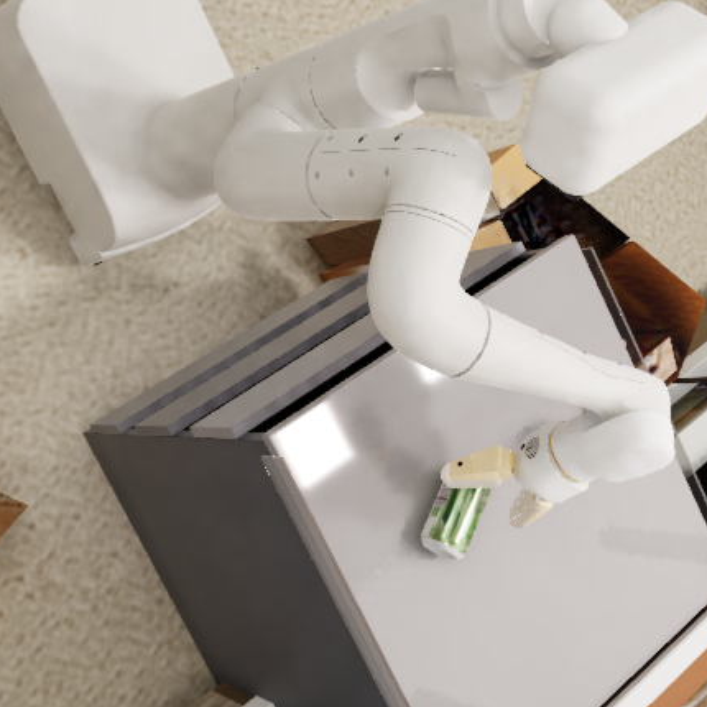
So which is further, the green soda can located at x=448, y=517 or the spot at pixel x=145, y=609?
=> The spot at pixel x=145, y=609 sits farther back.
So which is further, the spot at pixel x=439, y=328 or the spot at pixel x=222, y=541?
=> The spot at pixel x=222, y=541 sits farther back.
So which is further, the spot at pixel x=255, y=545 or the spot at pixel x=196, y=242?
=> The spot at pixel x=196, y=242 sits farther back.
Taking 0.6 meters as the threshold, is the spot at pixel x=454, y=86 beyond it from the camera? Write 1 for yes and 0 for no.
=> 1
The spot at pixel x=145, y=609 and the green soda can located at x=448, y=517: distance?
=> Somewhere around 0.95 meters.
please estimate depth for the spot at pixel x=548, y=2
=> 1.23 meters, roughly.
